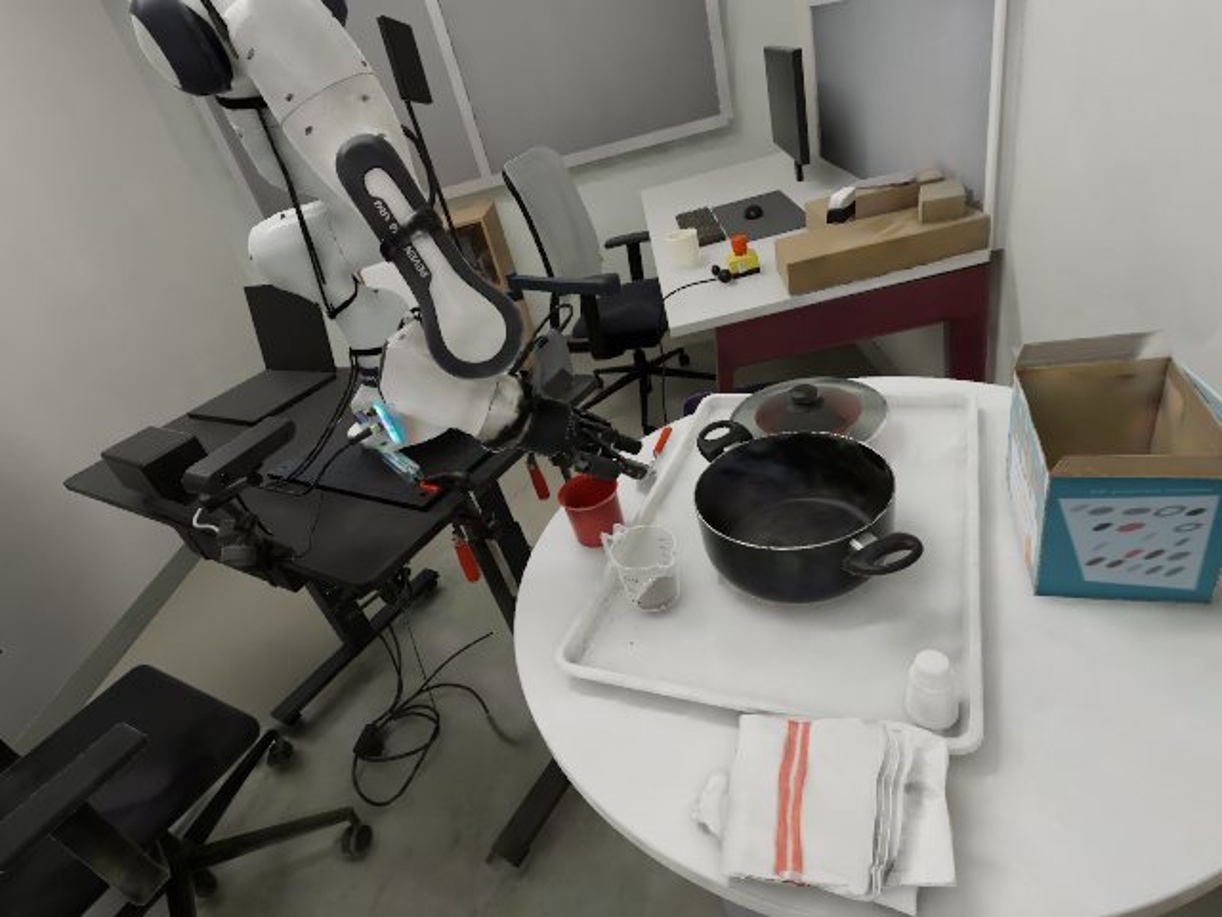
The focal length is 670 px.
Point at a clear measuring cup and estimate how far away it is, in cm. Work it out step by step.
Location: (646, 575)
Edge pixels: (637, 527), (645, 611)
Size in pixels = √((645 − 637)² + (611 − 527)²) = 84 px
Real size ≈ 10.6 cm
Depth = focal length × real size ÷ size in pixels = 670 × 10.6 ÷ 84 = 84.5 cm
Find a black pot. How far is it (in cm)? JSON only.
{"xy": [757, 514], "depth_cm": 96.3}
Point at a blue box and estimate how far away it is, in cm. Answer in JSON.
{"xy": [1117, 486], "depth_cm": 64.6}
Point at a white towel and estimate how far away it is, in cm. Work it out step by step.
Location: (854, 789)
Edge pixels: (729, 800), (948, 815)
Size in pixels = √((948 − 729)² + (815 − 800)²) = 220 px
Real size ≈ 17.6 cm
Depth = focal length × real size ÷ size in pixels = 670 × 17.6 ÷ 220 = 53.6 cm
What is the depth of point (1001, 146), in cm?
146.0
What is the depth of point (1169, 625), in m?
0.675
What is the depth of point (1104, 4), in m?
1.111
